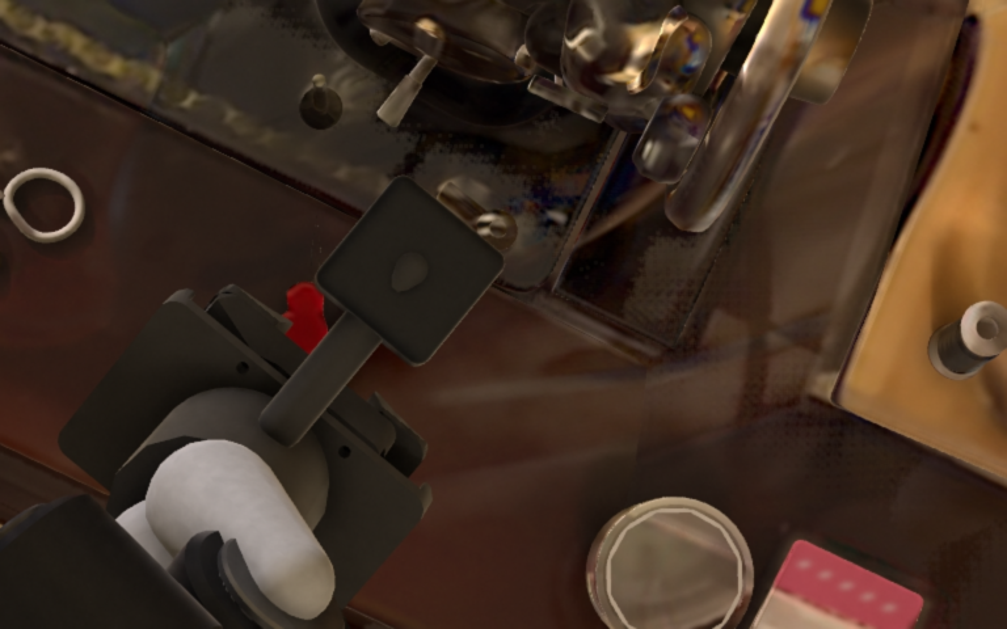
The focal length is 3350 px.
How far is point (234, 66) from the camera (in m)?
1.157
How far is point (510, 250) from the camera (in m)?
1.157
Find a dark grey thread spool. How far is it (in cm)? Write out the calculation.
Position in the image: (959, 349)
Edge pixels: (957, 319), (986, 362)
Size in pixels = √((986 − 957)² + (362 − 319)²) = 52 px
Actual size ≈ 1.7 cm
Distance from the camera = focal length × actual size ÷ size in pixels = 3350 × 1.7 ÷ 52 = 109.5 cm
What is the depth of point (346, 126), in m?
1.158
